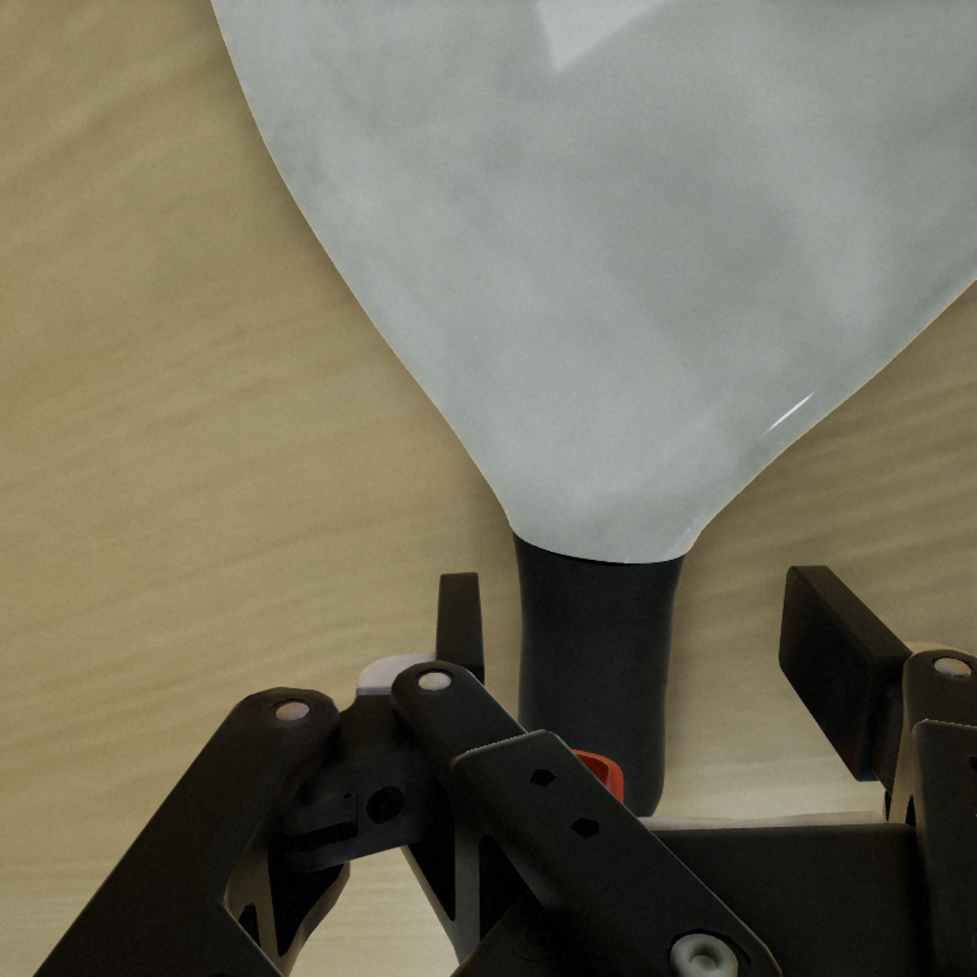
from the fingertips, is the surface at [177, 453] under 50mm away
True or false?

false

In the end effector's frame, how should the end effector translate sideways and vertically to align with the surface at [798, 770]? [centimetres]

5.4cm to the right, 6.4cm down

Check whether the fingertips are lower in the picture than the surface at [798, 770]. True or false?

false

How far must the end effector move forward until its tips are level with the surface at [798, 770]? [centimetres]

around 3.6cm

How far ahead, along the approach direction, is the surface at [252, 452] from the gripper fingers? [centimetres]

around 6.0cm

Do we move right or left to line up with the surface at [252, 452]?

left

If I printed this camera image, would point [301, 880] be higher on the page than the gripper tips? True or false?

false

